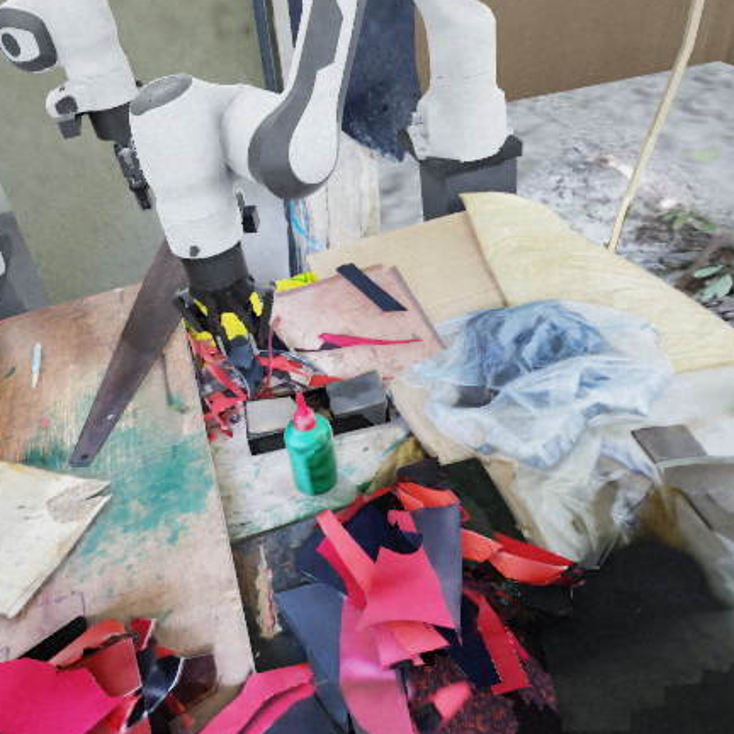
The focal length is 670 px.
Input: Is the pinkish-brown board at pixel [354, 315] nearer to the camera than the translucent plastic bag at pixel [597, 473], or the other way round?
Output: Between the pinkish-brown board at pixel [354, 315] and the translucent plastic bag at pixel [597, 473], the nearer to the camera turns out to be the translucent plastic bag.
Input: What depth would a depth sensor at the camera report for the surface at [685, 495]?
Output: Along the camera's viewing axis, the surface at [685, 495] is 661 millimetres out.
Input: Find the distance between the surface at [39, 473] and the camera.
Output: The range from the camera to the surface at [39, 473] is 759 millimetres.
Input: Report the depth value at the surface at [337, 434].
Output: From the look of it, the surface at [337, 434] is 830 millimetres from the camera.
